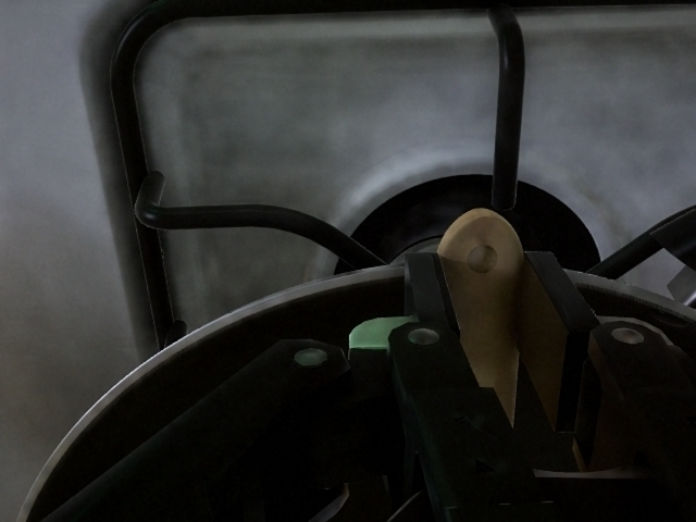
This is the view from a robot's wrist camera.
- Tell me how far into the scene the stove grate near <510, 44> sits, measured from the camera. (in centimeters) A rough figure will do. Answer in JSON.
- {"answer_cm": 20}
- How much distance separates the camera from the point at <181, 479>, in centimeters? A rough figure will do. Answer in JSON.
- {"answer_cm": 9}
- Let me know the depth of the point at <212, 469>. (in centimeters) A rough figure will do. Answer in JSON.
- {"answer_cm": 10}
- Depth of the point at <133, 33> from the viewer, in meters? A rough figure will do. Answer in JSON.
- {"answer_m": 0.23}
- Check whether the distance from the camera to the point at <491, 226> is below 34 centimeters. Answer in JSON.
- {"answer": true}
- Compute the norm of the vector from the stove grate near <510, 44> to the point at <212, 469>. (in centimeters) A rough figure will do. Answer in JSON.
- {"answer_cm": 15}
